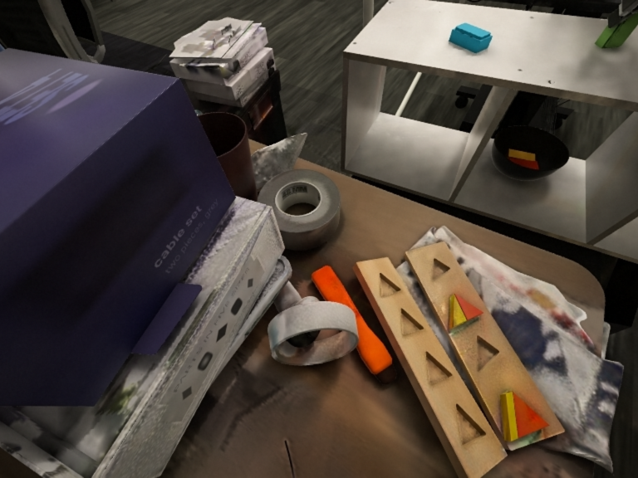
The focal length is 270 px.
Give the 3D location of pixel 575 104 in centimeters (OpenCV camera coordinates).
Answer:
(164.1, -86.4, 175.8)

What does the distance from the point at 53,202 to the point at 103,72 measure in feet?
0.330

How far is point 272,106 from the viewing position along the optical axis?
1178 mm

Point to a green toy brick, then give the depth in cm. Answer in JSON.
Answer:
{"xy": [621, 32], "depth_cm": 46.0}

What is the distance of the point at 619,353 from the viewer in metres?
0.981

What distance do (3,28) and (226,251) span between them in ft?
4.320

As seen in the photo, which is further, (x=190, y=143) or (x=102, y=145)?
(x=190, y=143)

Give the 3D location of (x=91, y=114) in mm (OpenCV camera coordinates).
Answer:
(-119, -65, 141)

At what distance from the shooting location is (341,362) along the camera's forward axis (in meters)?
0.301

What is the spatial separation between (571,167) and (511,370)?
750mm

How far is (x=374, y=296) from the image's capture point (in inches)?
12.06

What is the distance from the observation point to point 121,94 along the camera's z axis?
0.494ft

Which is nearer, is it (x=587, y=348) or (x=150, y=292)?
(x=150, y=292)

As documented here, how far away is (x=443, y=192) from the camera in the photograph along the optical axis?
0.713 meters

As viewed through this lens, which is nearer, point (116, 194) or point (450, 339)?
point (116, 194)

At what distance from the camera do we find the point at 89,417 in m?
0.177

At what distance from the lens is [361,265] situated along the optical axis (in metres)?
0.331

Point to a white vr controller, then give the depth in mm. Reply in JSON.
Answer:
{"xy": [298, 329], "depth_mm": 234}

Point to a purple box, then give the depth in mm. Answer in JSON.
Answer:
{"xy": [111, 196], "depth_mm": 138}

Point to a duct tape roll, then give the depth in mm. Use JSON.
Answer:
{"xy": [311, 231], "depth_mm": 343}

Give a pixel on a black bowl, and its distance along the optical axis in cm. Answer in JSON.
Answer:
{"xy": [551, 147], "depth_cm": 72.4}

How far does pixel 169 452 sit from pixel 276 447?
0.102 m

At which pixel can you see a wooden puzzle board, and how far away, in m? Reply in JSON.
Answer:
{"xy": [493, 362], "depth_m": 0.281}
